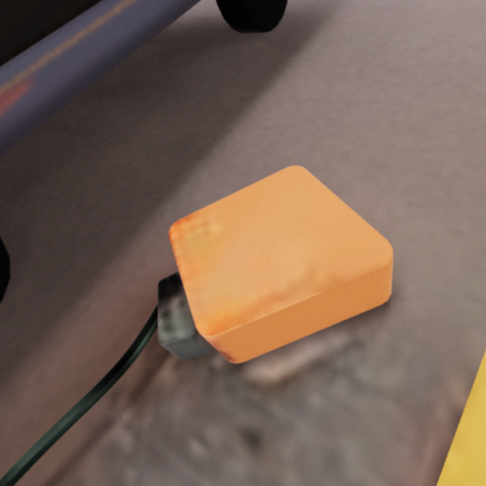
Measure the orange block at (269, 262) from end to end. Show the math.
Actual size ≈ 12.7 cm
Edges: (157, 309), (367, 222)
Size in the image = √((367 − 157)² + (309 − 222)²) = 227 px
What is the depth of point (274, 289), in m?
0.166
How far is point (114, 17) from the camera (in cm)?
23.0
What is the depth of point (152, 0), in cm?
25.1
